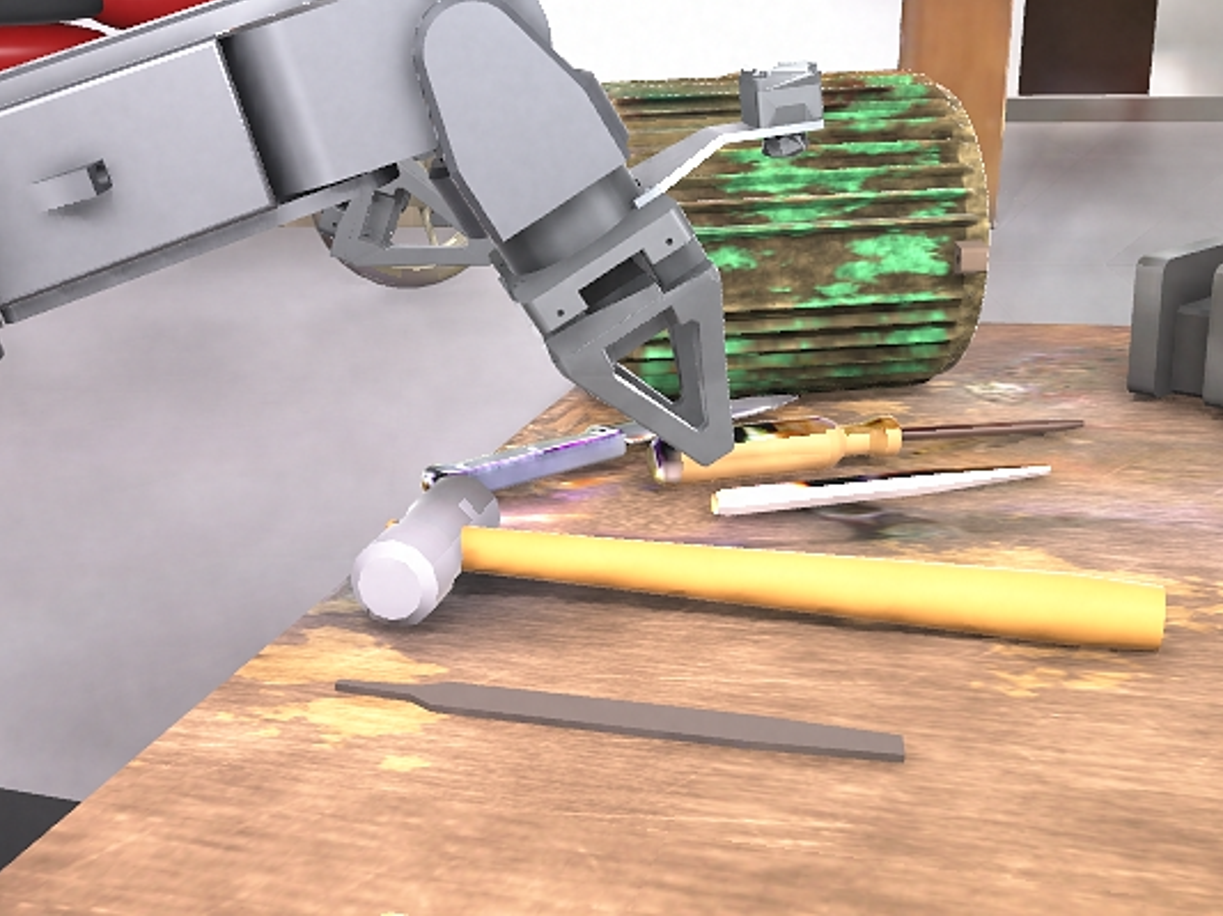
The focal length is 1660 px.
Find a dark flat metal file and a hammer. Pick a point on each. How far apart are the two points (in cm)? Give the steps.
Dark flat metal file: at (834, 738), depth ≈ 54.1 cm
Hammer: at (1070, 611), depth ≈ 60.1 cm
Offset across the image ≈ 10.4 cm
Depth offset = 60.1 - 54.1 = 6.0 cm
Total distance = sqrt(offset across the image^2 + depth offset^2) = sqrt(10.4^2 + 6.0^2) = 12.0 cm
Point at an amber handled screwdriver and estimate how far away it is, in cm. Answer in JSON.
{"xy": [799, 439], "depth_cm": 81.1}
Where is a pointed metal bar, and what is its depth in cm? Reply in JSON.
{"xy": [808, 499], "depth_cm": 76.8}
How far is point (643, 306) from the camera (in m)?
0.59
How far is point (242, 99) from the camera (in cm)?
57.6
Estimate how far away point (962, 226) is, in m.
0.89
